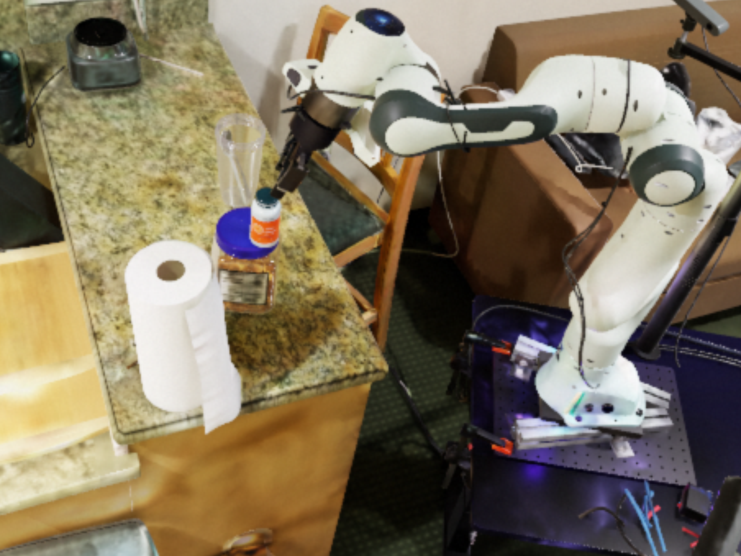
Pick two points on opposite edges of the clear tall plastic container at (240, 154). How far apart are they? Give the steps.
True size ≈ 8.5 cm
Edge pixels: (218, 160), (260, 160)
Size in pixels = 260 - 218 = 42 px
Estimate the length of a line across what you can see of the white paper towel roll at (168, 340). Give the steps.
True size ≈ 14.6 cm
Edge pixels: (136, 348), (226, 327)
Size in pixels = sqrt((226 - 136)^2 + (348 - 327)^2) = 92 px
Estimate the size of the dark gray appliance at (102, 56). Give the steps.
True size ≈ 18.2 cm
Edge pixels: (99, 16), (106, 90)
Size in pixels = sqrt((106 - 99)^2 + (90 - 16)^2) = 74 px
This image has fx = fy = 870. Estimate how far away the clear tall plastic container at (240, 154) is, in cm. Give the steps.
Depth = focal length * true size / size in pixels = 870 * 8.5 / 42 = 176.1 cm
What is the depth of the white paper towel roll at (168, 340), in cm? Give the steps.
Depth = focal length * true size / size in pixels = 870 * 14.6 / 92 = 138.1 cm
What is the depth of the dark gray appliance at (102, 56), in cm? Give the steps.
Depth = focal length * true size / size in pixels = 870 * 18.2 / 74 = 214.0 cm
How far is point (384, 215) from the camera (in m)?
2.42
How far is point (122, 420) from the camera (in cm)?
145.7
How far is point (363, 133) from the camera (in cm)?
133.3
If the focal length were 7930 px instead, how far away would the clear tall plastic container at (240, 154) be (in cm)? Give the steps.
Depth = focal length * true size / size in pixels = 7930 * 8.5 / 42 = 1604.9 cm
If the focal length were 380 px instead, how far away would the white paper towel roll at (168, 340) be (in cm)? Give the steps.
Depth = focal length * true size / size in pixels = 380 * 14.6 / 92 = 60.3 cm
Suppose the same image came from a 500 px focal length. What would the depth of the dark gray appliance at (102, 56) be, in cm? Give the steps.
Depth = focal length * true size / size in pixels = 500 * 18.2 / 74 = 123.0 cm
